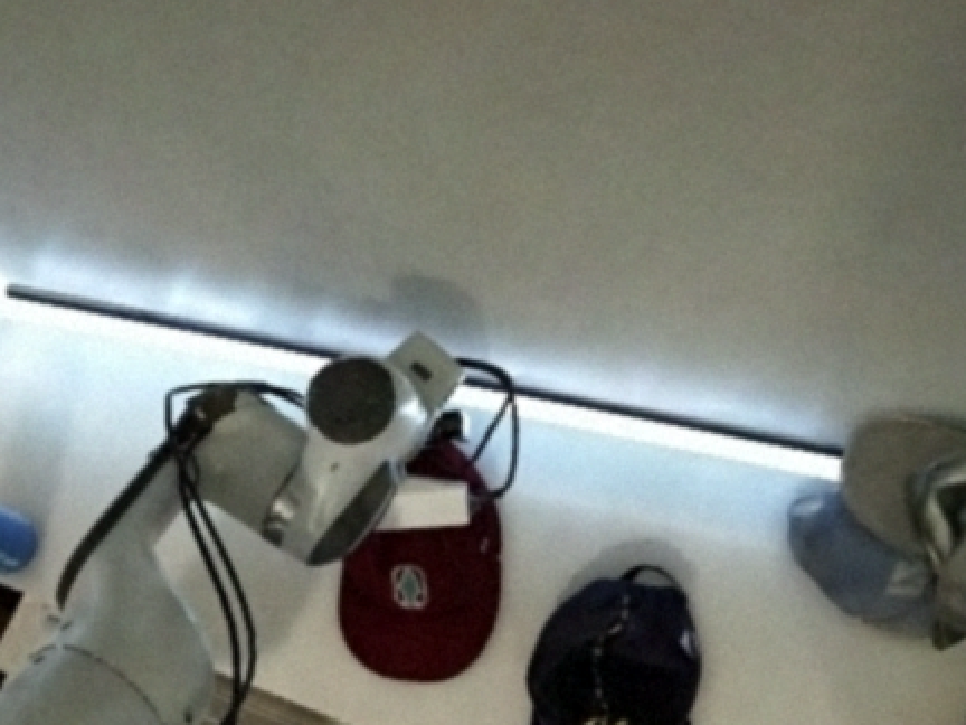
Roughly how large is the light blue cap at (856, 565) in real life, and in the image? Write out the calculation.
True span ≈ 19.1 cm
Endpoints: (789, 506), (932, 631)
Span in the image = √((932 − 789)² + (631 − 506)²) = 190 px
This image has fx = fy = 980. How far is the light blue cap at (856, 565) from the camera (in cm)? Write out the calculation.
Depth = focal length × true span ÷ span in the image = 980 × 19.1 ÷ 190 = 98.5 cm
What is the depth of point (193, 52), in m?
0.665
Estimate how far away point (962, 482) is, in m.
0.972
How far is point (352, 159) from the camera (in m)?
0.734
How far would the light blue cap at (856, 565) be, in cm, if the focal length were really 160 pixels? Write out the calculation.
Depth = focal length × true span ÷ span in the image = 160 × 19.1 ÷ 190 = 16.1 cm
